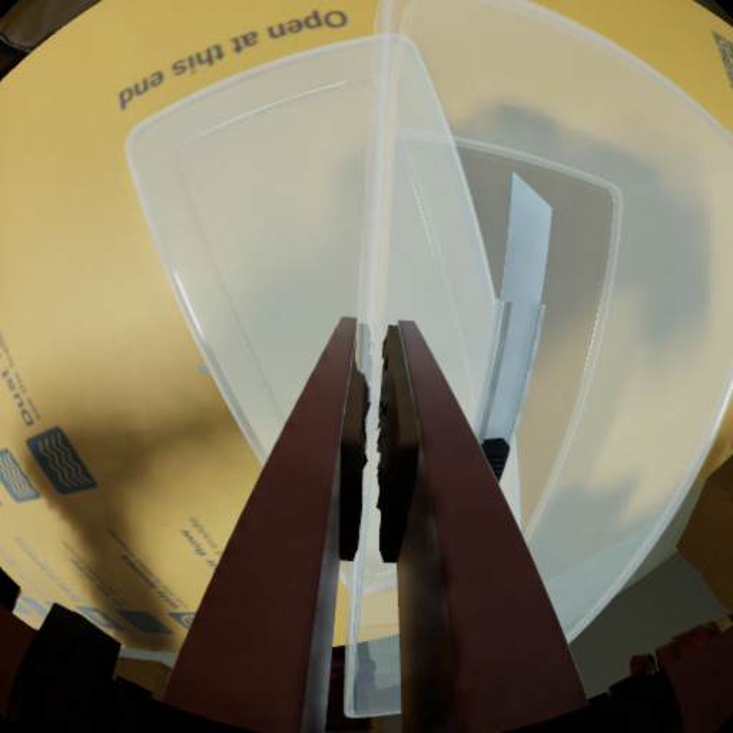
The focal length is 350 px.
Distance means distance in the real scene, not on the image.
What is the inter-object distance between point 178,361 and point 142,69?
133 millimetres

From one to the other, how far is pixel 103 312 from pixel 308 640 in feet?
0.53

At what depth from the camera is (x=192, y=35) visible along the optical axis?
0.08 meters

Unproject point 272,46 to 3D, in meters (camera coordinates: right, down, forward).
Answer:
(-0.037, -0.126, 0.092)

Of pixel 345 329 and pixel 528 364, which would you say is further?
pixel 528 364

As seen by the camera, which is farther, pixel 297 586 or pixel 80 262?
pixel 80 262

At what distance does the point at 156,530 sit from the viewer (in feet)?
0.56

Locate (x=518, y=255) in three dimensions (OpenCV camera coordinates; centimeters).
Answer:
(5.0, -3.6, 10.3)

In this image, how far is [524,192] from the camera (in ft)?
0.31

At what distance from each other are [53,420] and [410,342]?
201mm

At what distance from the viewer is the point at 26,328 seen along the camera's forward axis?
0.385 feet

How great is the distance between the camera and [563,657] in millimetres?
13

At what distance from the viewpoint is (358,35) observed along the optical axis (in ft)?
0.31

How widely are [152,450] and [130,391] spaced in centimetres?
3.3

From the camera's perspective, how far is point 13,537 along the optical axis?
16.8 cm

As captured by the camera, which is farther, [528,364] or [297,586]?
[528,364]

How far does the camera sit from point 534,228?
0.10 meters
